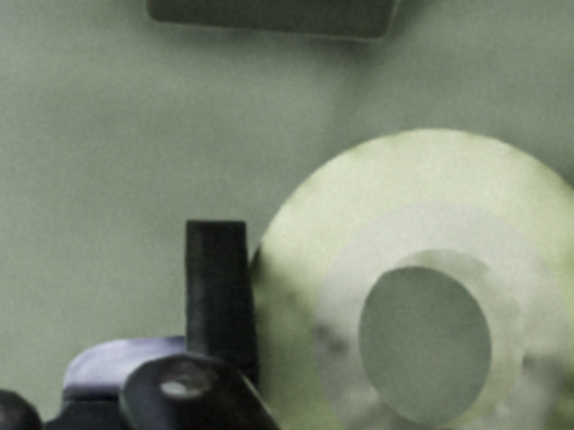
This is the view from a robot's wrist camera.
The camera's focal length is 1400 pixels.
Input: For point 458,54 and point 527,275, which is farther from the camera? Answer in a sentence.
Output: Point 458,54 is the more distant one.
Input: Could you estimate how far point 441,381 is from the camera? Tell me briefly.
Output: Close to 22.3 cm.
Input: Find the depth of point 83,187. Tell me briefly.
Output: About 22.8 cm.
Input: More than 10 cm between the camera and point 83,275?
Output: yes
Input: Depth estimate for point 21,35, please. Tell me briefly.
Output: About 23.5 cm.
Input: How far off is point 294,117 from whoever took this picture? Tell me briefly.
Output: About 23.4 cm from the camera.
